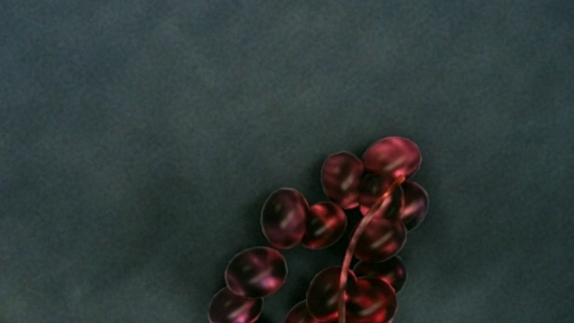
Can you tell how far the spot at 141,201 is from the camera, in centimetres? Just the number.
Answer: 18.8
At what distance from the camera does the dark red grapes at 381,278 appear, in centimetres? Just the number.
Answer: 16.7
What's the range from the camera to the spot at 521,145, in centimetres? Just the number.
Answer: 18.0
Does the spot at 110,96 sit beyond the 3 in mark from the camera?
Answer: Yes.
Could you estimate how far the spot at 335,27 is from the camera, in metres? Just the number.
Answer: 0.181
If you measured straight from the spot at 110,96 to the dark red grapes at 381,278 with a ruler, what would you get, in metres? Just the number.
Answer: 0.120
